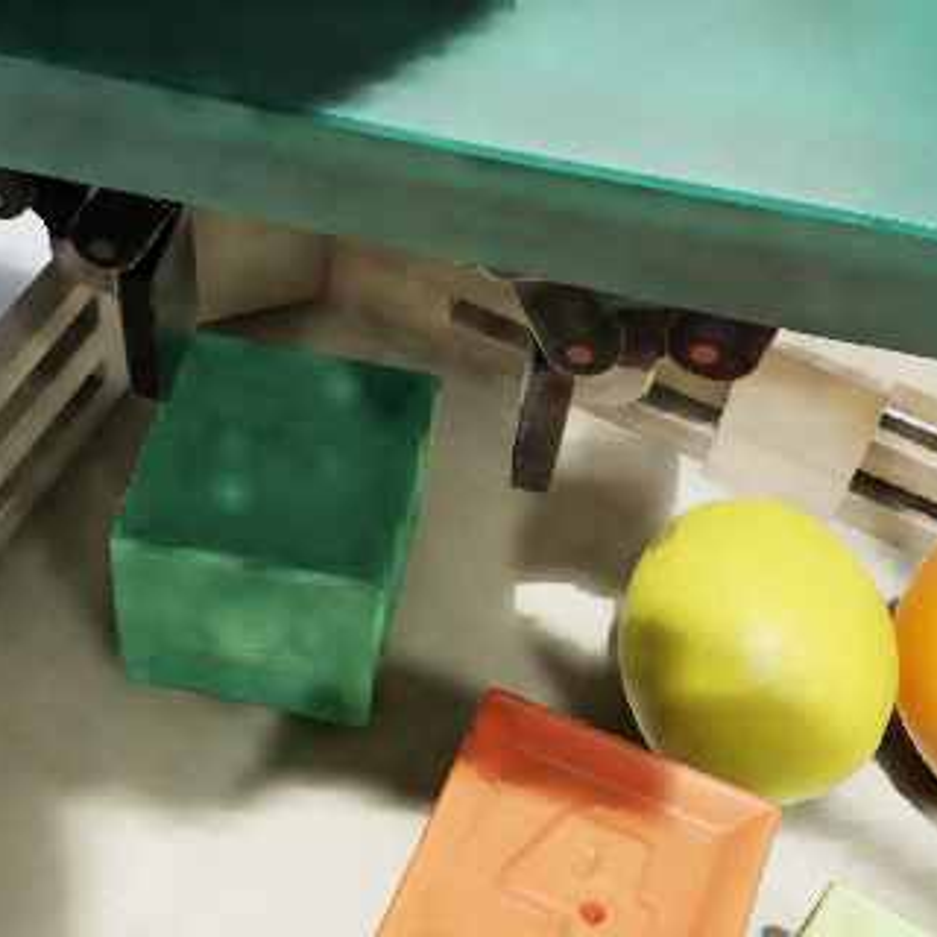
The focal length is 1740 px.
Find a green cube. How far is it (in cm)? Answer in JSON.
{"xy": [247, 519], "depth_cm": 33.0}
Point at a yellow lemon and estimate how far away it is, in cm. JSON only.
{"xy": [730, 698], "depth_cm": 31.6}
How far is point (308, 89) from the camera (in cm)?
12.0
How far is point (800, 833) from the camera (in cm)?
34.9
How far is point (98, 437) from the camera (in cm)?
40.4
